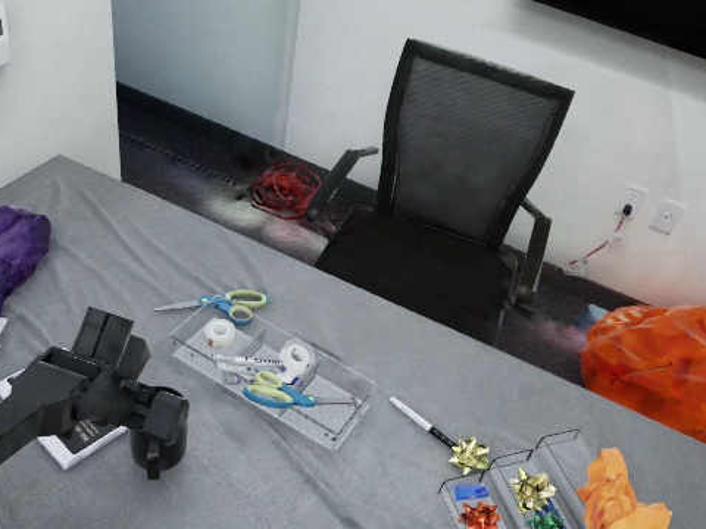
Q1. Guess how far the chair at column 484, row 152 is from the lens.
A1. 6.4 feet.

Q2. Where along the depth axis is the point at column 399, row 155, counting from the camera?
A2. 6.7 feet.

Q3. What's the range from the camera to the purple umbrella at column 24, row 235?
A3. 4.4 feet.

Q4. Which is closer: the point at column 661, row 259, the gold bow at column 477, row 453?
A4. The gold bow at column 477, row 453.

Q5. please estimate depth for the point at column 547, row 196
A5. 8.3 feet.

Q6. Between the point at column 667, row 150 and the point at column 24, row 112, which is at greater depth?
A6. The point at column 667, row 150.

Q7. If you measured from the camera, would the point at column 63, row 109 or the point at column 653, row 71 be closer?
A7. The point at column 63, row 109.

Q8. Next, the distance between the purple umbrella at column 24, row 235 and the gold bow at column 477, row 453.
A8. 2.9 feet.

